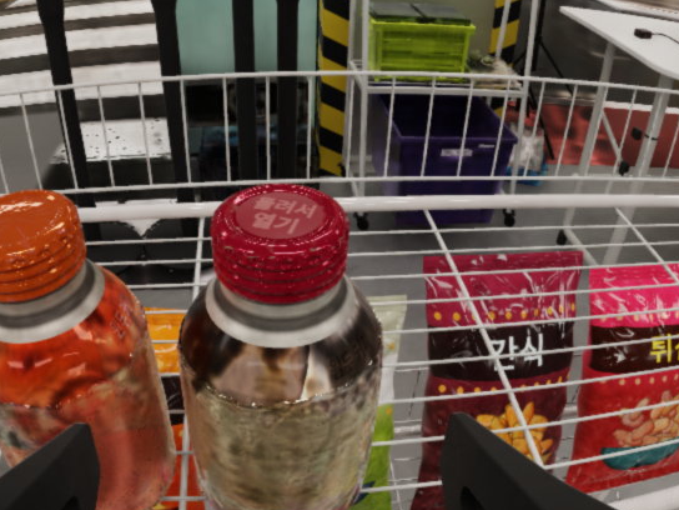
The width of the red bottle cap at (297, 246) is 4 centimetres.
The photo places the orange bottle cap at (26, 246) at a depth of 15 centimetres.
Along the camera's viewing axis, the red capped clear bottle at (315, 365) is 16 centimetres out.
